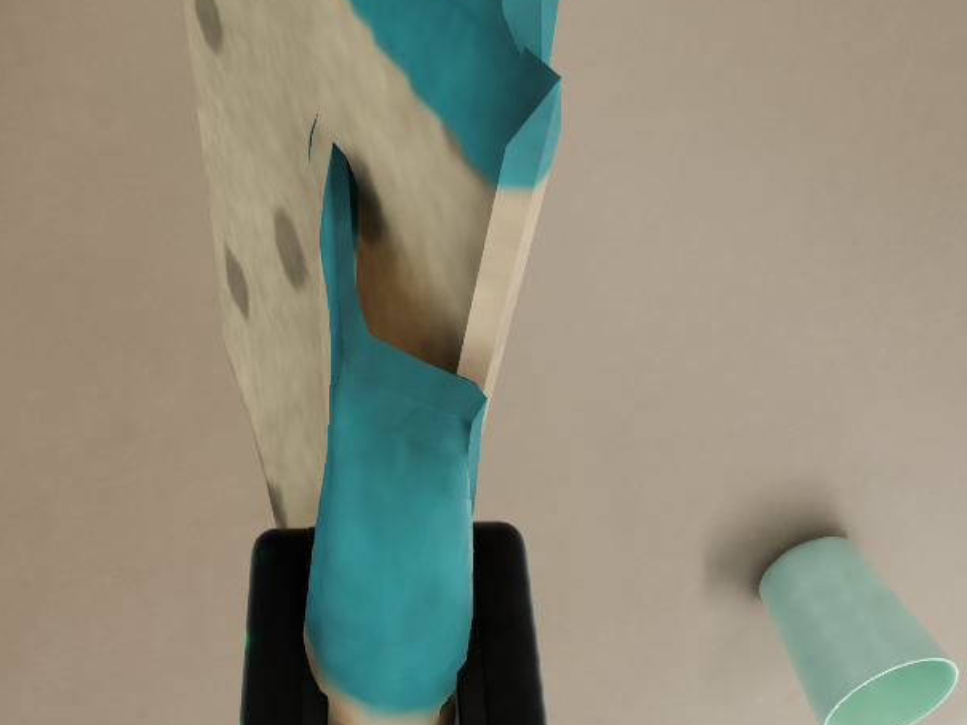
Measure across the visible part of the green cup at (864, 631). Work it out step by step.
Actual span: about 6.7 cm
Edges: (791, 664), (909, 611)
Span in the image = sqrt((909 - 791)^2 + (664 - 611)^2) = 129 px
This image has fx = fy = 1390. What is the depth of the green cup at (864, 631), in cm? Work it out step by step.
Depth = focal length * actual span / span in the image = 1390 * 6.7 / 129 = 72.2 cm
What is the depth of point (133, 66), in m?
0.450
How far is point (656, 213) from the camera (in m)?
0.564
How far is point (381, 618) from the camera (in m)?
0.097
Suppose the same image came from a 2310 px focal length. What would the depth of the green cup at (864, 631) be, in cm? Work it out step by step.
Depth = focal length * actual span / span in the image = 2310 * 6.7 / 129 = 120.0 cm
